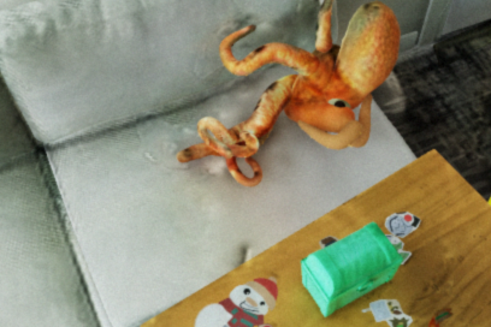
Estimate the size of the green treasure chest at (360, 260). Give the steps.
Physical size ≈ 14.8 cm
Edges: (309, 290), (390, 244)
Size in pixels = √((390 − 309)² + (290 − 244)²) = 93 px
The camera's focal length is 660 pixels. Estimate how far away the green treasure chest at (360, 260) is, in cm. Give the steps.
Distance from the camera = focal length × physical size / size in pixels = 660 × 14.8 / 93 = 105.0 cm
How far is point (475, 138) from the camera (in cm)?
246.3
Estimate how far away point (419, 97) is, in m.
2.554
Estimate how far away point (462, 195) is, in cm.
118.5
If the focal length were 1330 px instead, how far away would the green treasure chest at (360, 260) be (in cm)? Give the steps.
Distance from the camera = focal length × physical size / size in pixels = 1330 × 14.8 / 93 = 211.7 cm
